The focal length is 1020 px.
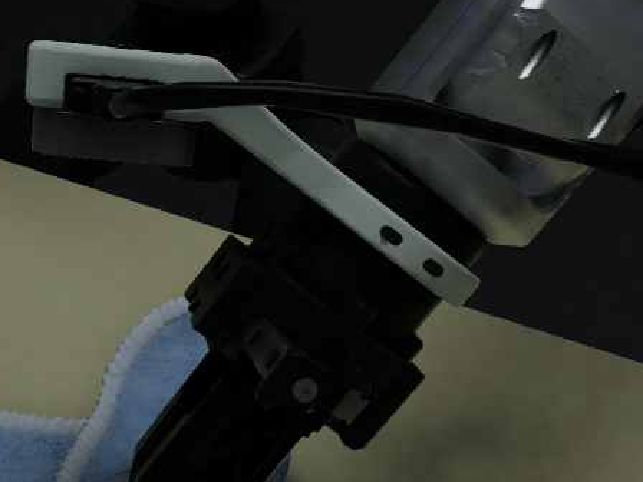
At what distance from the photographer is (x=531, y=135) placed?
0.218 metres

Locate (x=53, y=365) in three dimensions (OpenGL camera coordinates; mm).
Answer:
(-120, -56, -445)

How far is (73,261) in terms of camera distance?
0.494 meters

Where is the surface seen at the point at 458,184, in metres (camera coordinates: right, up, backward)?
(0.033, 0.014, -0.265)

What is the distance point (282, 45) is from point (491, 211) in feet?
1.606

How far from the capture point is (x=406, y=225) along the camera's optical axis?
26.7cm

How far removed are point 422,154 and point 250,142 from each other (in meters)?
0.043

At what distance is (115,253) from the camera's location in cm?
49.8

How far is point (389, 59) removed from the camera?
2.009 meters

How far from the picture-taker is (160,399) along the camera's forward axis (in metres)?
0.400

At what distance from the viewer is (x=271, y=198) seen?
0.710 metres

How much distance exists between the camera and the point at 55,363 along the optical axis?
1.461ft

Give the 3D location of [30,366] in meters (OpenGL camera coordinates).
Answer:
(-0.131, -0.057, -0.444)

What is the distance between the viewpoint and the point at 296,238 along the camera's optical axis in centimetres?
28.0
